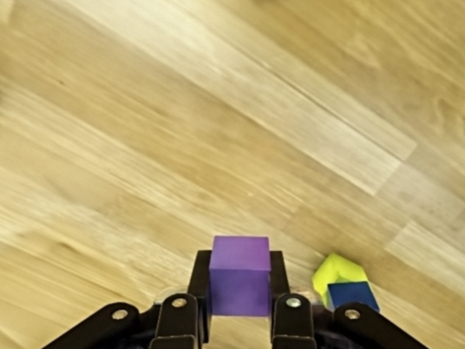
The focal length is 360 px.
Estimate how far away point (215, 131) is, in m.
0.213
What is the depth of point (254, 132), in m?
0.213
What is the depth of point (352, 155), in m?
0.220
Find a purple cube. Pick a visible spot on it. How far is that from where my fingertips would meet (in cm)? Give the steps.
Where the fingertips would meet: pixel (240, 269), depth ≈ 16.8 cm
Purple cube: pixel (237, 293), depth ≈ 15.2 cm
Ahead = object depth - fingertip depth = 15.2 - 16.8 = -1.6 cm
Right of the fingertips ≈ -0.1 cm
Down from the fingertips ≈ 0.7 cm
Distance = √(ahead² + right² + down²) = √((-1.6)² + (-0.1)² + 0.7²) = 1.7 cm
